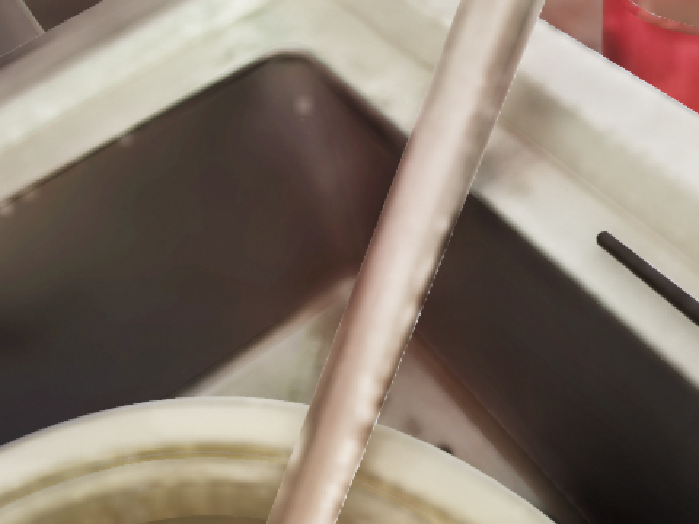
Compute the norm of the vector from the long utensil handle @ [492, 53] to the spot at pixel [101, 417]. In cm, please.

around 19.0cm

How far does the camera sit from the spot at pixel [229, 479]? In cm, please.

around 26.7cm

Based on this photo, what's the distance between the spot at pixel [637, 258] and the spot at pixel [175, 459]? In cm, please.

around 17.3cm

Depth-wise, which is further back, the spot at pixel [101, 417] or the spot at pixel [637, 258]?

the spot at pixel [101, 417]

Estimate depth: the long utensil handle @ [492, 53]. In cm, please.

around 23.9cm

How far is the spot at pixel [217, 415] from me, looking through this camera? In cm, please.

around 26.9cm

Estimate the camera's range to the spot at pixel [251, 403]. In cm, please.

around 26.9cm

Measure the spot at pixel [229, 479] to the spot at pixel [251, 403], straight line. In cm, please.

around 2.8cm

